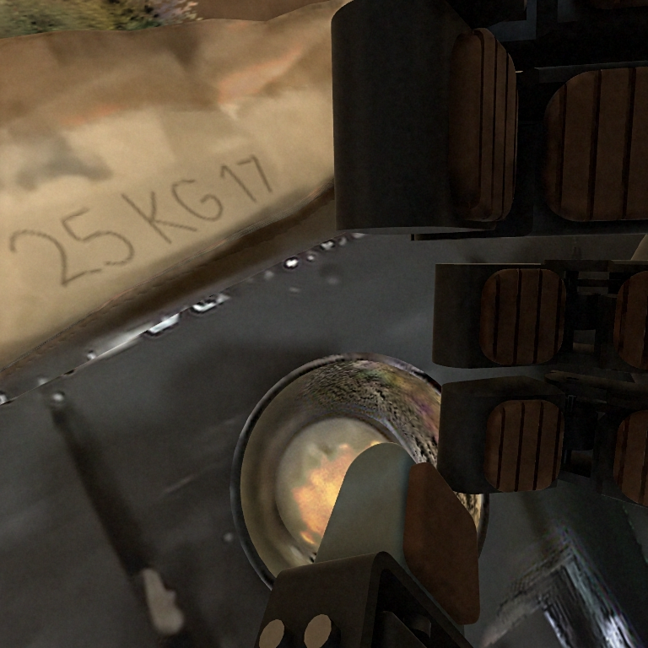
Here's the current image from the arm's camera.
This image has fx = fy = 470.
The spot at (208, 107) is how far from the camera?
Depth: 23.2 centimetres.

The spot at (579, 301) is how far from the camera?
Depth: 9.5 centimetres.

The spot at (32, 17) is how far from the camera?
Depth: 19.6 centimetres.

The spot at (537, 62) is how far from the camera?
Depth: 6.7 centimetres.

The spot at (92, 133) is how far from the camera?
Depth: 21.5 centimetres.

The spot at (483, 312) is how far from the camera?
Depth: 8.6 centimetres.

